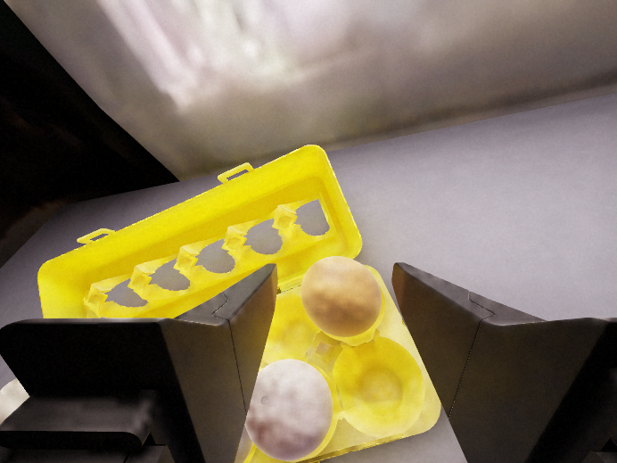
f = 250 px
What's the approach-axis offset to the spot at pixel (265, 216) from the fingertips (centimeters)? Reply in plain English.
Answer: Ignoring sideways offset, the spot at pixel (265, 216) is ahead of the fingertips along the approach axis by 11 cm.
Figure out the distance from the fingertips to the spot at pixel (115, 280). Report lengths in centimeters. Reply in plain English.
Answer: The Euclidean distance from the gripper fingertips to the spot at pixel (115, 280) is 21 cm.
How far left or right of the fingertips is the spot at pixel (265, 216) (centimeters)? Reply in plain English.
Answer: The off-center distance of the spot at pixel (265, 216) from the gripper centerline is 5 cm left.
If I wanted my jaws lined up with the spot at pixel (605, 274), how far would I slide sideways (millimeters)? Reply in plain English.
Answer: With respect to the gripper tips, the lateral displacement of the spot at pixel (605, 274) is 155 mm right.
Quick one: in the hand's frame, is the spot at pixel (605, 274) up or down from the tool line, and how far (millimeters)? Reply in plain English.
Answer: The up/down offset of the spot at pixel (605, 274) from the tool axis, in gripper coordinates, is 13 mm down.
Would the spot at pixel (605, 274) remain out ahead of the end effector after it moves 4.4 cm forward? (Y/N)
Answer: N
